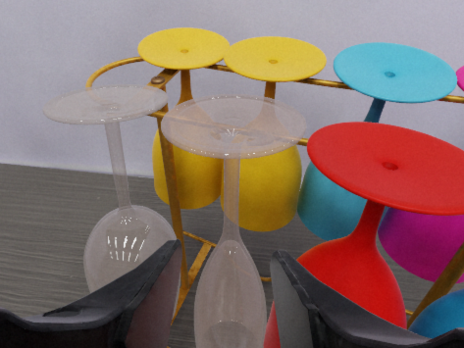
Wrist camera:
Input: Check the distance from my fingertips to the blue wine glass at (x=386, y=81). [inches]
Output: 6.3
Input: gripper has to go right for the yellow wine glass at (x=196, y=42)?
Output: No.
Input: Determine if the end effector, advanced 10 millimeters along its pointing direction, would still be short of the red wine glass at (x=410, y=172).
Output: Yes.
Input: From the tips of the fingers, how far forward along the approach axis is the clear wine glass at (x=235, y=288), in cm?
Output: 1.7
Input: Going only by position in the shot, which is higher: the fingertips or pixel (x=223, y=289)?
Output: The fingertips.
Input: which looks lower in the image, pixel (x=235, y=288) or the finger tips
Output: Pixel (x=235, y=288).
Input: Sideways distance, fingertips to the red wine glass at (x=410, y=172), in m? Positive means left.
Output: -0.081
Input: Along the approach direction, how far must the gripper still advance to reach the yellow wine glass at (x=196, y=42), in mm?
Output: 188
